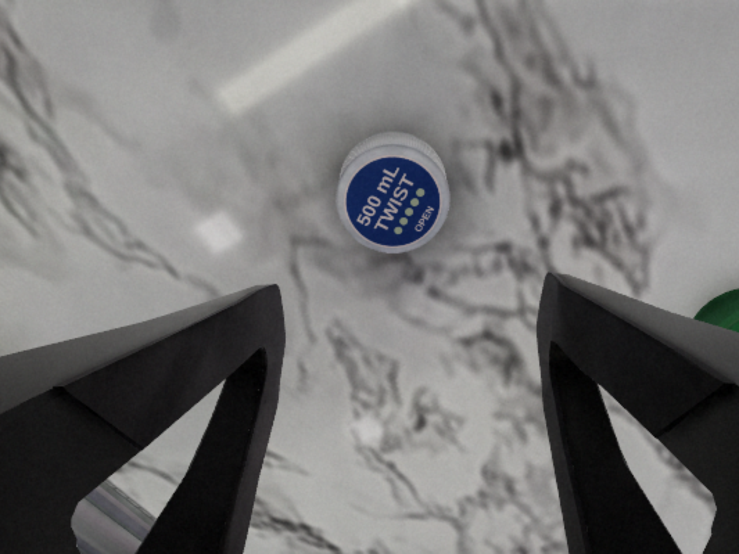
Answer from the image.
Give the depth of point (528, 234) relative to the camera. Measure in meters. about 0.148 m
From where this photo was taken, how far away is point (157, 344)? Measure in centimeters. about 5.4 cm
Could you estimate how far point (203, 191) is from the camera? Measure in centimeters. about 14.6 cm
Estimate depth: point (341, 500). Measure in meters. about 0.209 m
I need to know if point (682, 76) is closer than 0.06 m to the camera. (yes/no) no
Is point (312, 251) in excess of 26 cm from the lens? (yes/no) no
